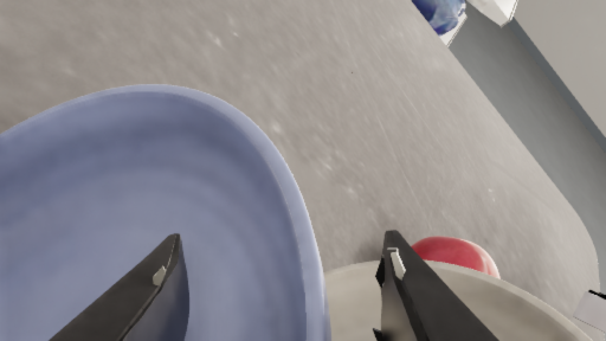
In this image, the point at (x=229, y=188) sits on the gripper's left.
Between the point at (x=17, y=218) and the point at (x=156, y=180), the closer to the fingers is the point at (x=156, y=180).
Only counting the approach direction, the point at (x=229, y=188) is forward of the fingertip plane by 4 cm.
